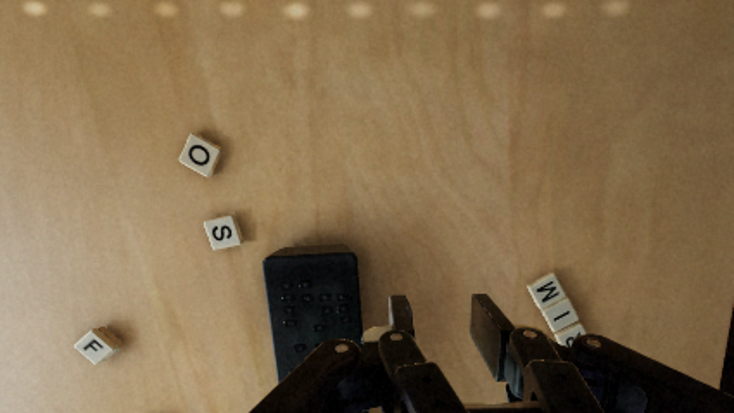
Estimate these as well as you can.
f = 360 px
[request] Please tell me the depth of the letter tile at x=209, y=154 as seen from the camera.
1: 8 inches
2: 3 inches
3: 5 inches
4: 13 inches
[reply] 1
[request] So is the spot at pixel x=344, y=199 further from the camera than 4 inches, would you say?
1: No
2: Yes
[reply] 2
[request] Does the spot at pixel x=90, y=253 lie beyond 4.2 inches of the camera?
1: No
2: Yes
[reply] 2
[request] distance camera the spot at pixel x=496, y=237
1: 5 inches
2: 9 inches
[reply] 2
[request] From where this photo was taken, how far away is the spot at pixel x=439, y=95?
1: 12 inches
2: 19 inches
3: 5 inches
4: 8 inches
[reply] 4
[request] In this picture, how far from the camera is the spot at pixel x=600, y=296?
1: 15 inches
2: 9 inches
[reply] 2
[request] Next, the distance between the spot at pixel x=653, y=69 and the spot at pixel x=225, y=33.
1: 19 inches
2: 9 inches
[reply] 2
